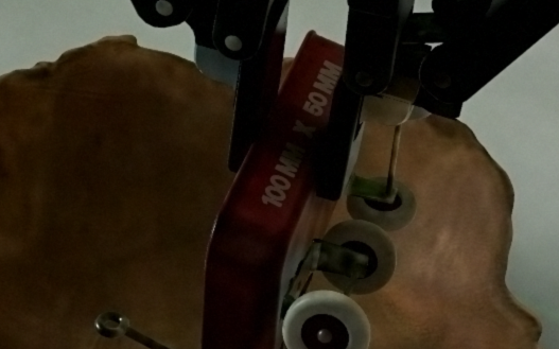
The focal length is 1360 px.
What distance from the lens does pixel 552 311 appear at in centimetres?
51.1

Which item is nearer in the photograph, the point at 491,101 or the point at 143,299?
the point at 143,299

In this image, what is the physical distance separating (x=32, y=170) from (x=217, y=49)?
17.0 cm

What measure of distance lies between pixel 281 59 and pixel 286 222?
1.91 inches

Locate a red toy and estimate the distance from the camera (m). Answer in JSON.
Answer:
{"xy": [271, 256], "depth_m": 0.328}

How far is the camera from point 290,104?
1.203ft

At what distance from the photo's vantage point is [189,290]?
483 mm

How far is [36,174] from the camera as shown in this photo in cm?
48.4

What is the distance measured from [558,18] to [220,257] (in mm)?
98

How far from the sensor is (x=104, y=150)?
49.7cm

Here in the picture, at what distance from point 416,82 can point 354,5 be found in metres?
0.029

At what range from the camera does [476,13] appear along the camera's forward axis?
1.088 ft

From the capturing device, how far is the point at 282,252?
329mm

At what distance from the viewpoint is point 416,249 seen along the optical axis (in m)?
0.483

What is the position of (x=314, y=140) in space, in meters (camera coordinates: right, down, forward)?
(0.009, -0.009, 0.358)

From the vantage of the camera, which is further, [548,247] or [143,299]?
[548,247]

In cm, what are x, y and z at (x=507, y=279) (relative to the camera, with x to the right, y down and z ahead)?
(8.8, 4.0, 52.2)
